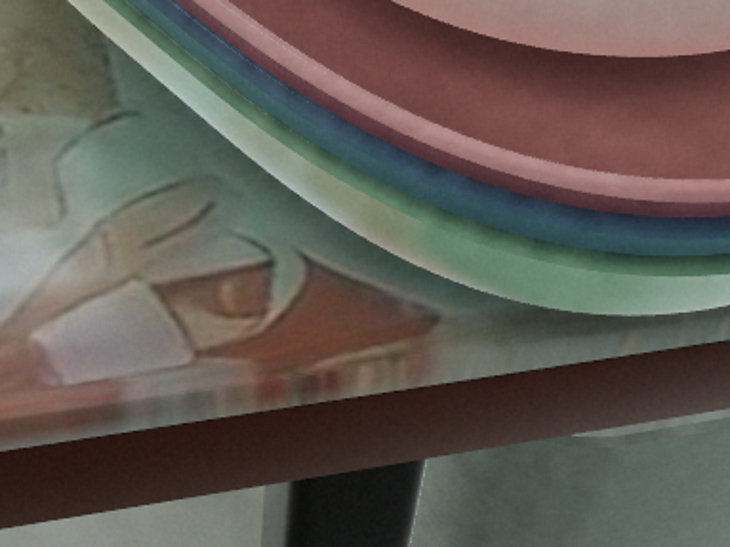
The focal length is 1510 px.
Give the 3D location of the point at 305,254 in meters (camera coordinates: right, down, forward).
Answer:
(-0.007, -0.002, 0.171)

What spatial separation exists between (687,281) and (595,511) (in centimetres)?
39.7

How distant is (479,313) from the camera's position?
0.168 metres

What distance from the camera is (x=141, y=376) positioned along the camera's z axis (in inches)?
6.27

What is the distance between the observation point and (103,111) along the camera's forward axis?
0.183 metres

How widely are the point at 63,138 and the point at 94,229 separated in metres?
0.015

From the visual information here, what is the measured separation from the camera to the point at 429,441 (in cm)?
17.6

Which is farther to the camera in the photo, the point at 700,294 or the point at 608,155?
the point at 608,155

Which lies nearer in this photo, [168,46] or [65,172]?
[168,46]

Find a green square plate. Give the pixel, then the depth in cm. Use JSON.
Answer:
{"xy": [385, 218], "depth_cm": 14.4}

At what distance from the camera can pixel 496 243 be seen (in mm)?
139

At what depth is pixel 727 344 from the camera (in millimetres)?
175

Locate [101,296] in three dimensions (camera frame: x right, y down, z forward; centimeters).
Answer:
(-2.8, 0.2, 16.5)

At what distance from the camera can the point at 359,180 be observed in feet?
0.466

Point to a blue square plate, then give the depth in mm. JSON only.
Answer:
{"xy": [567, 227], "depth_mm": 135}

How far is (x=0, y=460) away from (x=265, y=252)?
36 mm

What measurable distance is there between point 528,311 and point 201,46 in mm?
48

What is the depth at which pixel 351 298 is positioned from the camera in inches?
6.61
